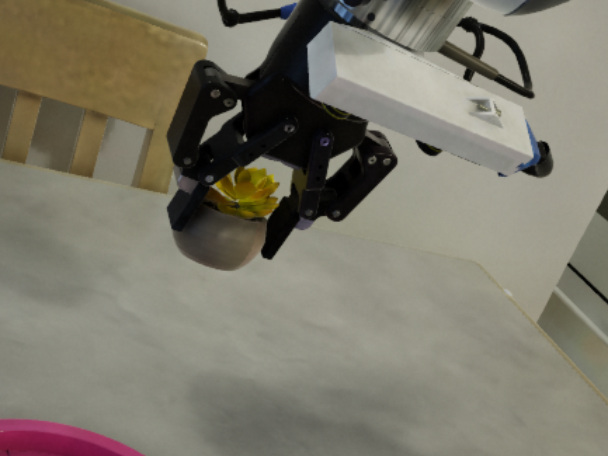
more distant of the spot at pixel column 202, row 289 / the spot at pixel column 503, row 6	The spot at pixel column 202, row 289
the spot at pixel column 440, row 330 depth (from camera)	91.2 centimetres
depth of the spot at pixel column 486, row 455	74.2 centimetres
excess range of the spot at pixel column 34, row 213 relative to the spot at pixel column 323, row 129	22.0 centimetres
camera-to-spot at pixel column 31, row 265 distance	73.6 centimetres
